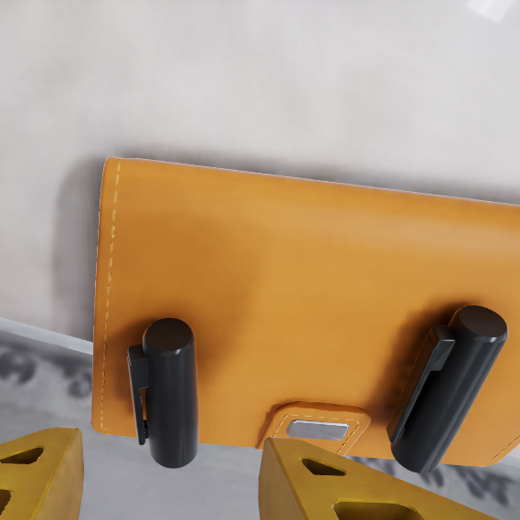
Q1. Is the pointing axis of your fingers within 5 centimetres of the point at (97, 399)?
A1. yep

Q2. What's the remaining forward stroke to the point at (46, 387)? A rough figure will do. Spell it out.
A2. nine centimetres

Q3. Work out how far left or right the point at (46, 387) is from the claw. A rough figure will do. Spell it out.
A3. five centimetres left

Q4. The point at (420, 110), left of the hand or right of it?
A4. right

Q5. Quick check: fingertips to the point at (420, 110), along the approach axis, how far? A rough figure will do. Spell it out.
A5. three centimetres

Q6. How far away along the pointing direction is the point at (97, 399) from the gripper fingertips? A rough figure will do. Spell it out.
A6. three centimetres

